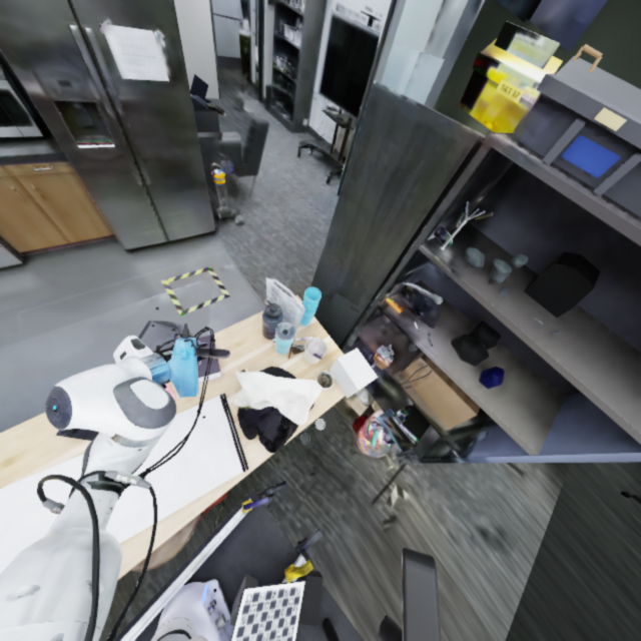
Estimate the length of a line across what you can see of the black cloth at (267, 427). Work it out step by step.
Actual size: about 22.9 cm
Edges: (241, 406), (285, 442)
Size in the image = sqrt((285 - 241)^2 + (442 - 406)^2) = 57 px
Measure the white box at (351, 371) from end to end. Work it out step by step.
Actual size: about 15.8 cm
Edges: (341, 356), (362, 387)
Size in the image = sqrt((362 - 341)^2 + (387 - 356)^2) = 37 px
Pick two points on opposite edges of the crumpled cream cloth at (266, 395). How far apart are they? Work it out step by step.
Actual size: about 30.6 cm
Edges: (240, 390), (313, 404)
Size in the image = sqrt((313 - 240)^2 + (404 - 390)^2) = 74 px
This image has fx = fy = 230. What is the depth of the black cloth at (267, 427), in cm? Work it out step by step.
Distance = focal length * actual size / size in the image = 230 * 22.9 / 57 = 92.4 cm
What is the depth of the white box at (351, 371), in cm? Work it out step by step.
Distance = focal length * actual size / size in the image = 230 * 15.8 / 37 = 98.2 cm
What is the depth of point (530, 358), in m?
1.184
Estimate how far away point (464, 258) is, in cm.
95.5
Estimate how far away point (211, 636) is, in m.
0.575
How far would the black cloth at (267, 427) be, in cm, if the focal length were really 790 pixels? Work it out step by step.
Distance = focal length * actual size / size in the image = 790 * 22.9 / 57 = 317.4 cm
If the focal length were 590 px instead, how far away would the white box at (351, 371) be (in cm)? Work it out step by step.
Distance = focal length * actual size / size in the image = 590 * 15.8 / 37 = 251.9 cm
